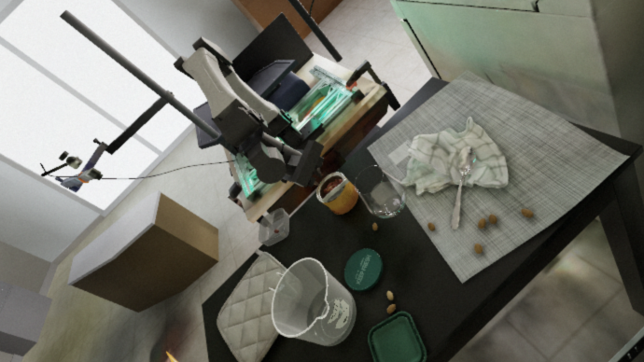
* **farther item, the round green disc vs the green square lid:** the round green disc
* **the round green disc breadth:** 8.8 centimetres
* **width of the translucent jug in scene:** 15.5 centimetres
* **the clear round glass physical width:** 11.5 centimetres
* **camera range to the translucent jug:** 72.7 centimetres
